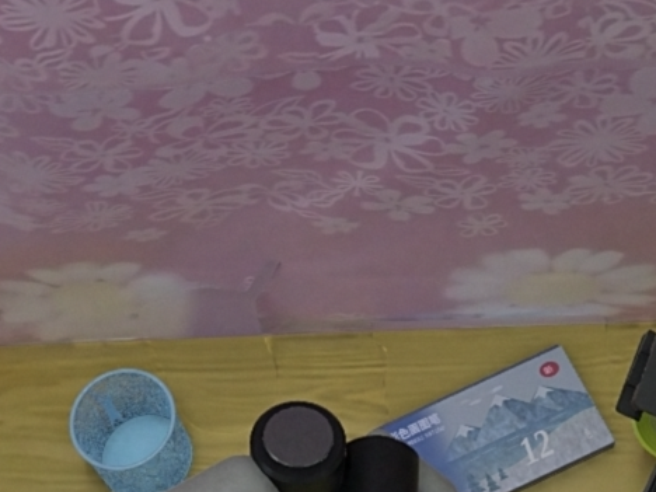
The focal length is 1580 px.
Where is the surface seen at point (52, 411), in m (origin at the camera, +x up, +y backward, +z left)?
(-0.151, -1.454, 0.251)

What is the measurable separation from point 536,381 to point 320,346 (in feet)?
0.658

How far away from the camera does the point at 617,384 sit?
4.623 ft

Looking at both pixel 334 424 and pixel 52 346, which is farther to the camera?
pixel 52 346

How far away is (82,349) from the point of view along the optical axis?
1.479 metres

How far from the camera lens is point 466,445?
54.40 inches

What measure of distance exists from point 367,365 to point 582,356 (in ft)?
0.636

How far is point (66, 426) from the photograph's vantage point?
144.6cm

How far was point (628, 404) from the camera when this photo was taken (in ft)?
3.915

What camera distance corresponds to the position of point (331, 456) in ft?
3.410

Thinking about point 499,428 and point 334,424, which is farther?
point 499,428

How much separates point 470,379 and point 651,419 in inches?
8.46

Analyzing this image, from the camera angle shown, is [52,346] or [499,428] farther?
[52,346]

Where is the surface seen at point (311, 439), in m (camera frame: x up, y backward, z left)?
(-0.127, -1.042, 0.010)

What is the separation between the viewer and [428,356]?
4.724 ft

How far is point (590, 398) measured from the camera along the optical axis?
4.556 feet

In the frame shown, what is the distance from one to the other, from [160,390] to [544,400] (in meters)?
0.335
